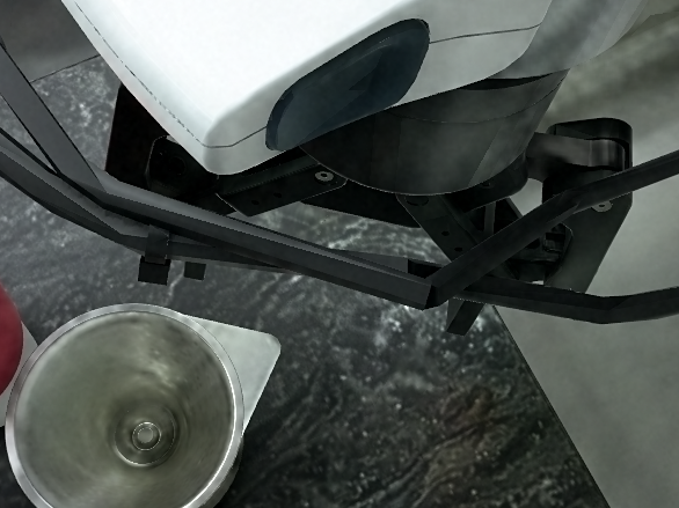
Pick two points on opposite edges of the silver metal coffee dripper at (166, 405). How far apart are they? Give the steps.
Real span ≈ 11.5 cm
Edges: (7, 405), (255, 405)
Span in pixels = 255 - 7 = 248 px
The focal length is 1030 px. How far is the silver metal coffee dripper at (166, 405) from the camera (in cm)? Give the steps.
Depth = focal length * real span / span in pixels = 1030 * 11.5 / 248 = 47.8 cm
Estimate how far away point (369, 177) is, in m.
0.24
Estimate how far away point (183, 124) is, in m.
0.17
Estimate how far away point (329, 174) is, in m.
0.28
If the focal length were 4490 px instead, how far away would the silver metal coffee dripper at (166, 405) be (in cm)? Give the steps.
Depth = focal length * real span / span in pixels = 4490 * 11.5 / 248 = 208.2 cm
